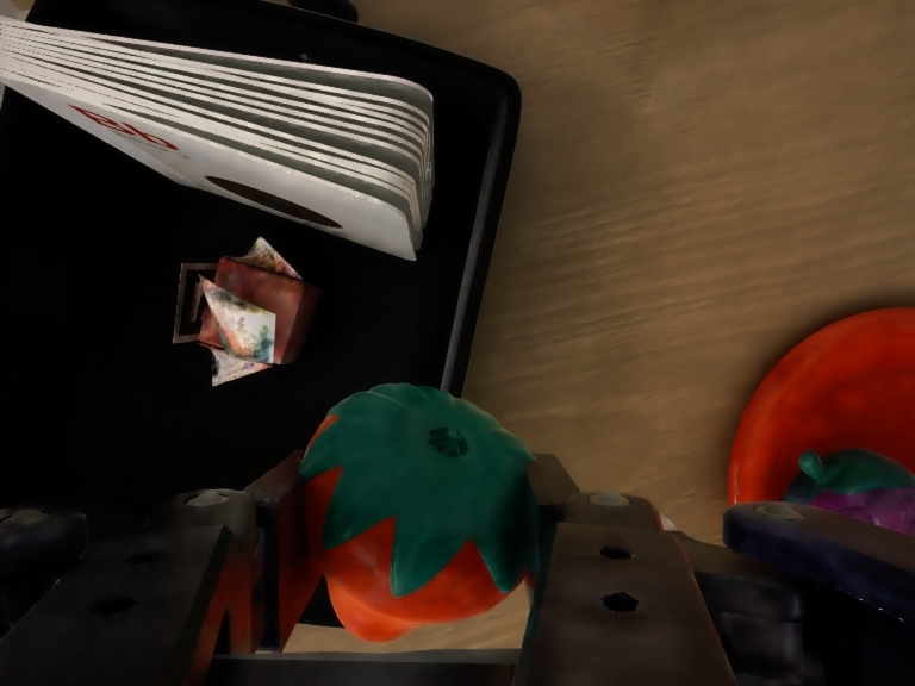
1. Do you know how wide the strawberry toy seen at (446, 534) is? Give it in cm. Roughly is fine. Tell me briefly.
Best guess: 4 centimetres.
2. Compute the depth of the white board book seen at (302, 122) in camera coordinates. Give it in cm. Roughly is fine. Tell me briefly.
Close to 13 centimetres.
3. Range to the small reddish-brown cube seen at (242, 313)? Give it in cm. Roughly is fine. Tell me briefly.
The camera is 19 centimetres from the small reddish-brown cube seen at (242, 313).
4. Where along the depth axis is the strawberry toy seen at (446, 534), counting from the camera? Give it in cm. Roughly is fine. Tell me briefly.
The depth is 9 centimetres.
